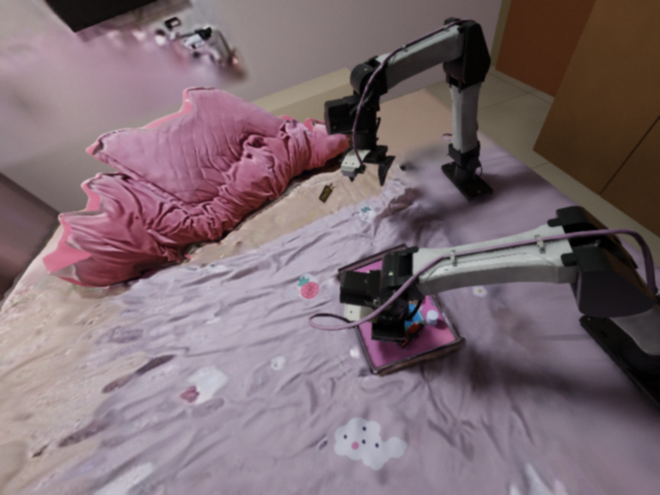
Range to point (125,208)?
Answer: 93.2 centimetres.
Please identify which of the crumpled pink fabric located at (135,213) and the shallow rectangular tray located at (458,333) is nearest the camera.
Answer: The shallow rectangular tray.
Compute the depth of point (179,168) in camera coordinates.
Answer: 102.5 centimetres.
For this image, determine the depth of point (523,248).
Answer: 31.3 centimetres.
Distance, point (523,248) to the crumpled pink fabric located at (135,213)?
Answer: 113.5 centimetres.
Point (416,45) is it farther from camera than point (113,277)?
Answer: Nope.
Work out how far the shallow rectangular tray located at (458,333) is from point (113,277).
Answer: 119.3 centimetres.
What's the z-distance of point (235,179) from the camera?
Answer: 103.7 centimetres.
